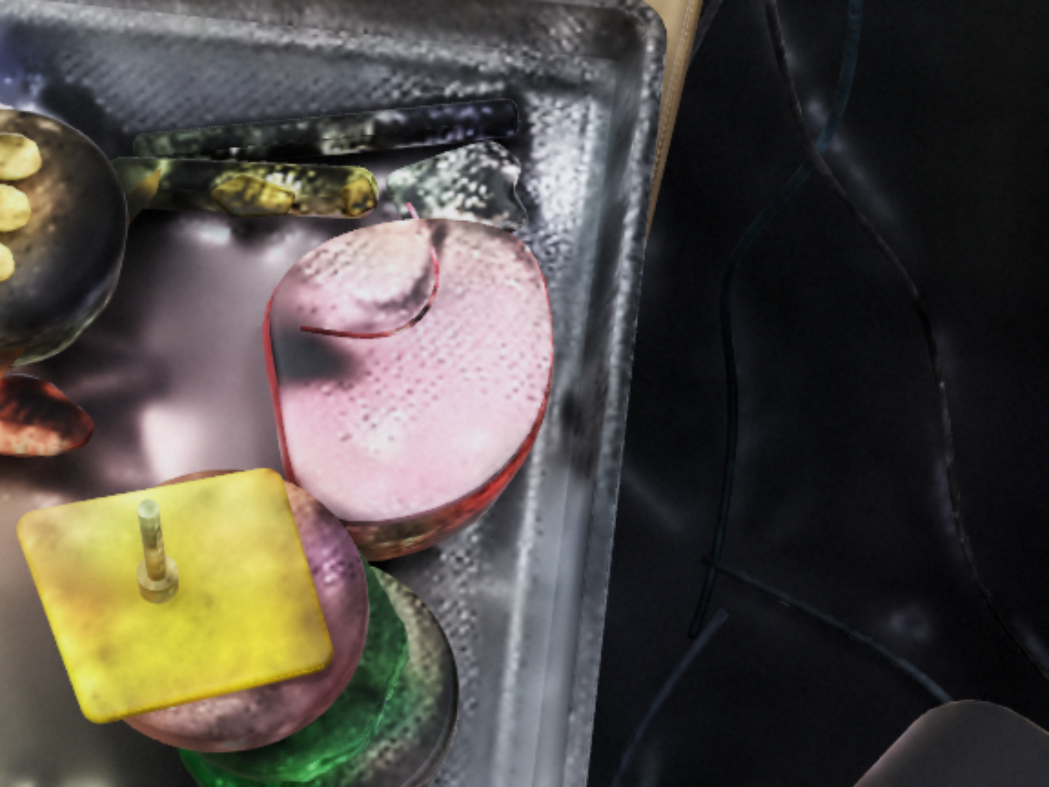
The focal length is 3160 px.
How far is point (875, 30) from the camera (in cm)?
190.5
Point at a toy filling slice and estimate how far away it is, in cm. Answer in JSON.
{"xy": [270, 724], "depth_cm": 90.3}
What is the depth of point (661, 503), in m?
1.743
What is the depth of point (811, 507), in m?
1.740
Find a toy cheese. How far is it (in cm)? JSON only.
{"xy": [79, 574], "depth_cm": 92.5}
